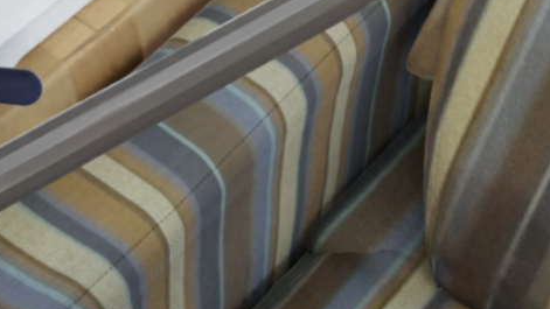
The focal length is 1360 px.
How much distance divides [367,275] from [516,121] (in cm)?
19.4

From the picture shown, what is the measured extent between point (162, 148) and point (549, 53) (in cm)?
29.0

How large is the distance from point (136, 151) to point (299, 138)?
143 millimetres

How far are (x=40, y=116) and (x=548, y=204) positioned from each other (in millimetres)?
377

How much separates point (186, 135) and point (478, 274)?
0.273 metres

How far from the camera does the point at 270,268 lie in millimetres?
1147

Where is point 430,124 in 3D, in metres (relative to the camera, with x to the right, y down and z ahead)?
(0.122, -0.024, 1.064)

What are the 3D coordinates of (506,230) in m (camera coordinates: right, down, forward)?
(0.178, 0.058, 1.038)

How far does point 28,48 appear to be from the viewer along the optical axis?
3.160ft

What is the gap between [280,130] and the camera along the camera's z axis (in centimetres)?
99.1

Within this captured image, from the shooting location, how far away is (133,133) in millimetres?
390

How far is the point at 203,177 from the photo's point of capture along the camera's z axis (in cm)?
94.5

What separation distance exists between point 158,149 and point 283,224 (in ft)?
0.643

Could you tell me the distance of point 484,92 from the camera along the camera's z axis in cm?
102.0

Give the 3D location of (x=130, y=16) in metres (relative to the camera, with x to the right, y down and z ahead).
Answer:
(-0.104, -0.099, 0.999)

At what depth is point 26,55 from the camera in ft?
3.175

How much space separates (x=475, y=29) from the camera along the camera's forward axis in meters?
1.015

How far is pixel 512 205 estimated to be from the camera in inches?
40.48
